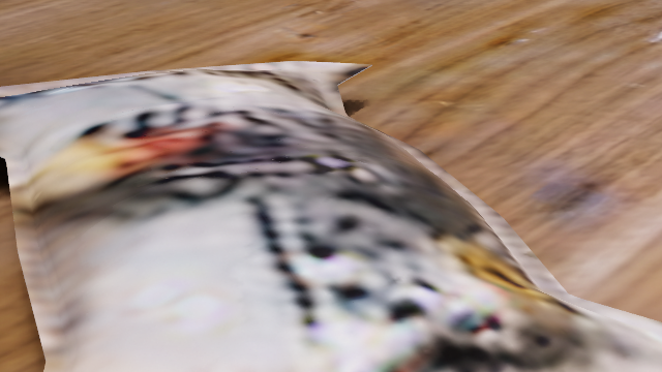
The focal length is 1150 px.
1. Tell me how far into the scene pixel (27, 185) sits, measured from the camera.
Roughly 234 millimetres.
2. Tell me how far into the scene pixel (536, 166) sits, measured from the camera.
Roughly 282 millimetres.
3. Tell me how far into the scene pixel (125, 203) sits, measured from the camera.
Roughly 206 millimetres.
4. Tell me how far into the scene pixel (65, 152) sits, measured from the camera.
Roughly 236 millimetres.
